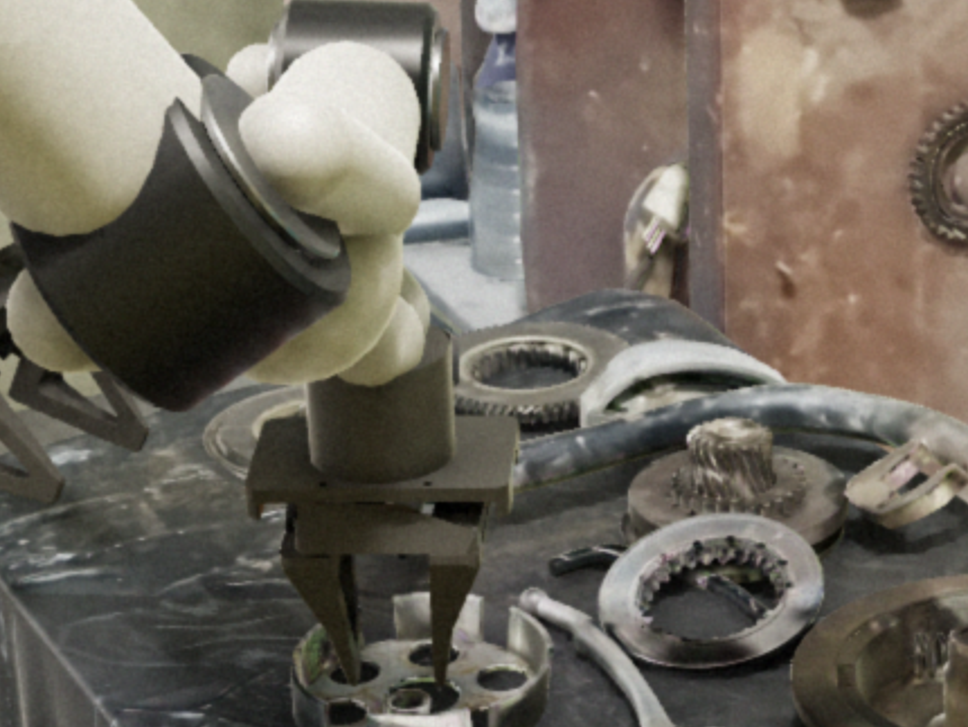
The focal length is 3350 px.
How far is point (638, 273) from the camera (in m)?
2.266
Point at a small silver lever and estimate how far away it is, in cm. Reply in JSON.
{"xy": [651, 714], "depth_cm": 134.1}
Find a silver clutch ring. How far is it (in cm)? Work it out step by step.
Pixel: (680, 543)
Opposite edges: (599, 593), (823, 593)
Apparent span = 823 - 599 = 224 px
Actual span ≈ 9.6 cm
Distance from the camera = focal length · actual span / apparent span = 3350 · 9.6 / 224 = 143.6 cm
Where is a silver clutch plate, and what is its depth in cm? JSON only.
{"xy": [516, 707], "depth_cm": 134.7}
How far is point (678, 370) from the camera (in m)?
1.571
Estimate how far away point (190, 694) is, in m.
1.404
